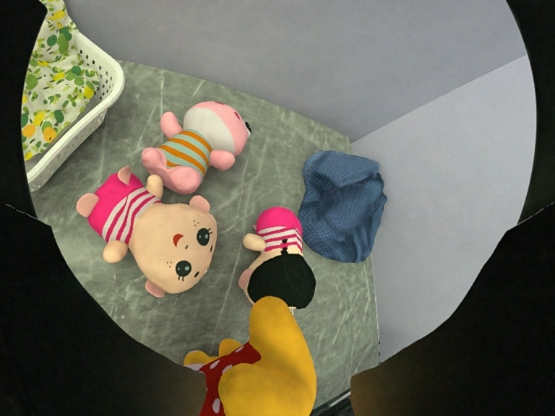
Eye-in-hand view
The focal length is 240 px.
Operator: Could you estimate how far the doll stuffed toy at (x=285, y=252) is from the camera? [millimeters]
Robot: About 361 millimeters.
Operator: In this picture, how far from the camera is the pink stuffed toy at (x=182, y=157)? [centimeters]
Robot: About 30.4 centimeters.
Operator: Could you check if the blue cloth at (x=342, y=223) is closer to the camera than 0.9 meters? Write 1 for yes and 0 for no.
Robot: 1
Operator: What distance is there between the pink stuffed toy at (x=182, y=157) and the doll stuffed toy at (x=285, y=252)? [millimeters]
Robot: About 204 millimeters.
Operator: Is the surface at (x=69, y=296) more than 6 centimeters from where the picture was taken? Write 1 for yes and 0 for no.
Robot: 0
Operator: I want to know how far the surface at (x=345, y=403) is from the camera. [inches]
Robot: About 16.5 inches.
